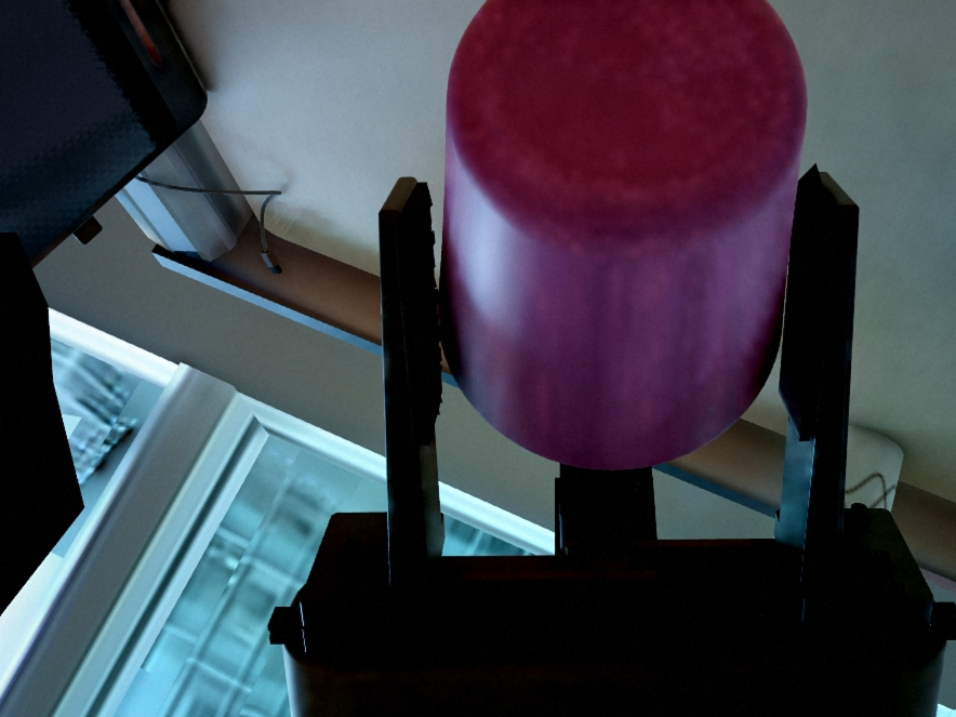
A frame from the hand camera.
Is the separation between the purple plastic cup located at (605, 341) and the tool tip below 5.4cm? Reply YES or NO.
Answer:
NO
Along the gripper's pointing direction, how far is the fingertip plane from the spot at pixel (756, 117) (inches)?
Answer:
I'd say 3.1in.
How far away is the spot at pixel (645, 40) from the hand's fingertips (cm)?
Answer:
9.1cm in a straight line.
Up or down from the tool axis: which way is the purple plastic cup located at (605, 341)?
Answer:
It's down in the gripper's frame.
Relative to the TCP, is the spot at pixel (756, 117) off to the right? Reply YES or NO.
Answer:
YES
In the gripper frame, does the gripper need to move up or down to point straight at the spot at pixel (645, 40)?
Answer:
Move the gripper up.
